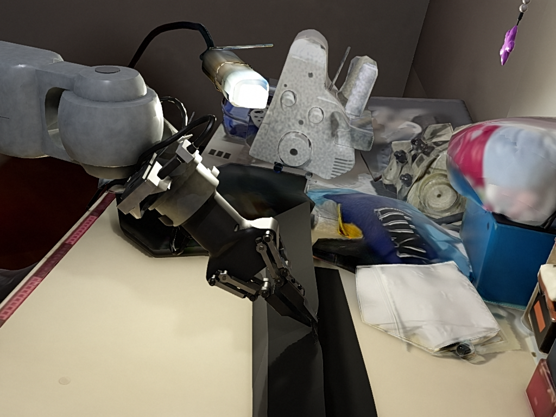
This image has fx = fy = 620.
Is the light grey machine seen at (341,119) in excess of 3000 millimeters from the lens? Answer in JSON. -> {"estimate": false}
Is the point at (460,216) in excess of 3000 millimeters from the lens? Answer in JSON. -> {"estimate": false}
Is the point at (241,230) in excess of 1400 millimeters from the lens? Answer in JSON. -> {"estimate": false}
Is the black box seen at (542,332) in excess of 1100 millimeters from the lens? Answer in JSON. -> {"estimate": false}
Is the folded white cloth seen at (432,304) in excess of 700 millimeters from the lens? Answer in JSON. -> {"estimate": true}
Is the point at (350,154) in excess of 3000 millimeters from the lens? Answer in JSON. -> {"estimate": false}
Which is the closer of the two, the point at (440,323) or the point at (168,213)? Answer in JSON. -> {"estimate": "point at (168,213)"}
